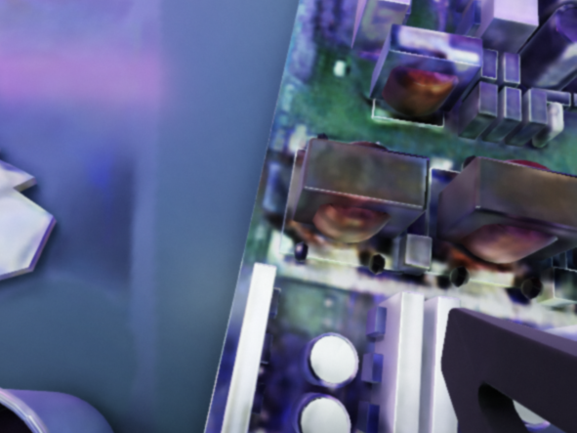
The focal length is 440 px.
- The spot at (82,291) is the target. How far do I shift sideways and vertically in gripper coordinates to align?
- left: 78 mm, then down: 54 mm
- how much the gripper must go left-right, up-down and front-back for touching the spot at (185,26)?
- left: 39 mm, then up: 69 mm, then forward: 214 mm
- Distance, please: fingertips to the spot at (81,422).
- 108 mm
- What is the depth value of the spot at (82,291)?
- 211 mm
